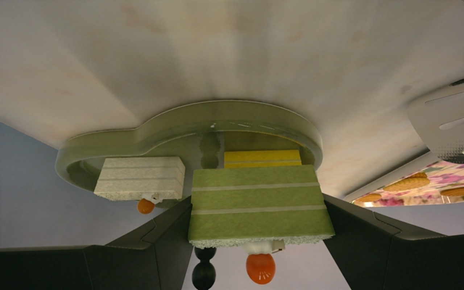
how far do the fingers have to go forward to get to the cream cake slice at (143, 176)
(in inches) 1.9 in.
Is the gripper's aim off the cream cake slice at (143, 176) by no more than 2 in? No.
